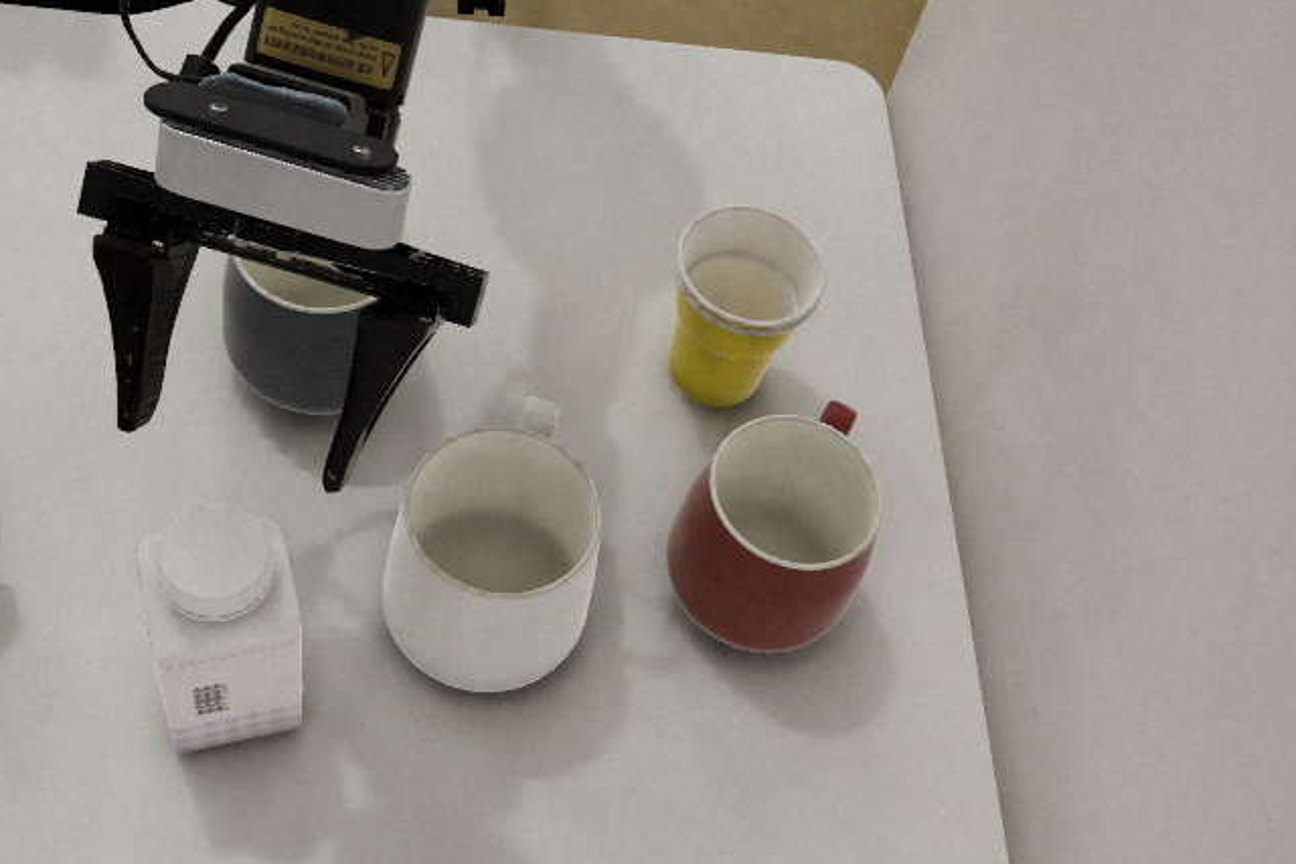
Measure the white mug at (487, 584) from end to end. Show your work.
Actual size ~ 13.1 cm
Edge pixels: (466, 689), (525, 398)
Size in the image = sqrt((525 - 466)**2 + (689 - 398)**2) = 297 px
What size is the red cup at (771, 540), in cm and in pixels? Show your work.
Actual size ~ 12.5 cm
Edge pixels: (721, 641), (840, 402)
Size in the image = sqrt((840 - 721)**2 + (641 - 402)**2) = 267 px
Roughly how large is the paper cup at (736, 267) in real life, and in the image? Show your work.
Actual size ~ 7.3 cm
Edge pixels: (678, 267), (824, 267)
Size in the image = 824 - 678 = 146 px
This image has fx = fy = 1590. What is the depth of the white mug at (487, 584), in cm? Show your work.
Distance from the camera = focal length * actual size / size in the image = 1590 * 13.1 / 297 = 70.1 cm
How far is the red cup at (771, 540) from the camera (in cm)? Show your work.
Distance from the camera = focal length * actual size / size in the image = 1590 * 12.5 / 267 = 74.4 cm
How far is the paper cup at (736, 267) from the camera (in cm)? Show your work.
Distance from the camera = focal length * actual size / size in the image = 1590 * 7.3 / 146 = 79.5 cm
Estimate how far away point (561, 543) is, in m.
0.744
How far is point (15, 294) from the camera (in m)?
0.777
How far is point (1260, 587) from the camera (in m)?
0.542
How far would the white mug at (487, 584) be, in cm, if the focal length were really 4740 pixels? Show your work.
Distance from the camera = focal length * actual size / size in the image = 4740 * 13.1 / 297 = 209.1 cm
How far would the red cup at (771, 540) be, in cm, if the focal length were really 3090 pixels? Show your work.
Distance from the camera = focal length * actual size / size in the image = 3090 * 12.5 / 267 = 144.7 cm
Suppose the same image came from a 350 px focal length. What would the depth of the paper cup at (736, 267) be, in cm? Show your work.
Distance from the camera = focal length * actual size / size in the image = 350 * 7.3 / 146 = 17.5 cm
